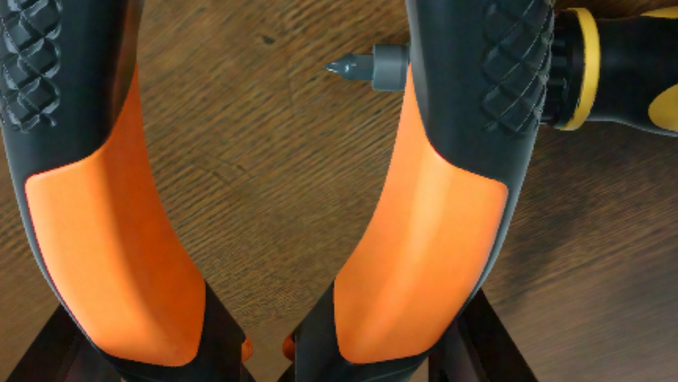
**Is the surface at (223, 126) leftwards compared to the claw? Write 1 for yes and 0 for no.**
1

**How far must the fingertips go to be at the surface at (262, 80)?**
Approximately 90 millimetres.

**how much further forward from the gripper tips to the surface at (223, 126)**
Approximately 86 millimetres.

